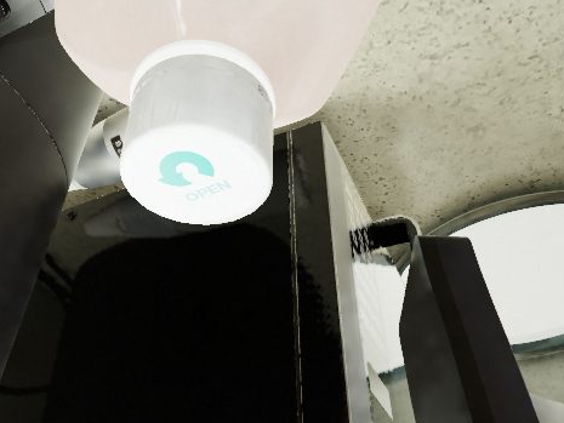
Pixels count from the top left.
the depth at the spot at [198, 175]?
11.8 centimetres.
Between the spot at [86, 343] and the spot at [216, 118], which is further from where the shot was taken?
The spot at [86, 343].
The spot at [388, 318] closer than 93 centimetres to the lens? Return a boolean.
True
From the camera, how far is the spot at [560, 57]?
45.7 centimetres.
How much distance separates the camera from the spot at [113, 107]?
48.4 centimetres.
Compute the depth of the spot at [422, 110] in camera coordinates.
49.3 centimetres.
